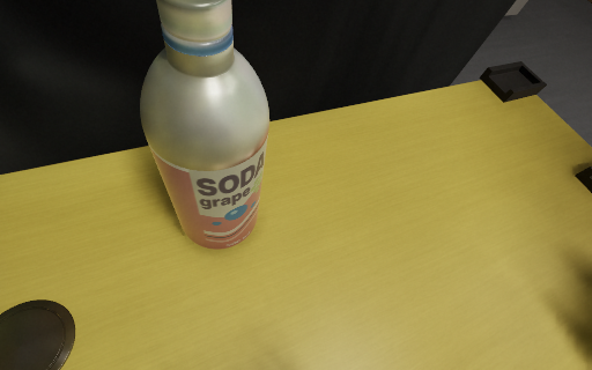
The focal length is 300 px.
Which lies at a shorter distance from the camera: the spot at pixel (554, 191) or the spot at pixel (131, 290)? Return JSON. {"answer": "spot at pixel (131, 290)"}
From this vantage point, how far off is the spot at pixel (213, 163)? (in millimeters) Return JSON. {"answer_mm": 143}
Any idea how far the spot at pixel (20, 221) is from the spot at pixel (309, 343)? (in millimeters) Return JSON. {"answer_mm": 248}
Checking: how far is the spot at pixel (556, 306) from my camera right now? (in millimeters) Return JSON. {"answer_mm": 276}
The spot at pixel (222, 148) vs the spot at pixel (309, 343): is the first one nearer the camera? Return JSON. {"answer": true}
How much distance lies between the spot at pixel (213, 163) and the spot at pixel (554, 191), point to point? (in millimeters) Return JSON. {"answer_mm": 406}
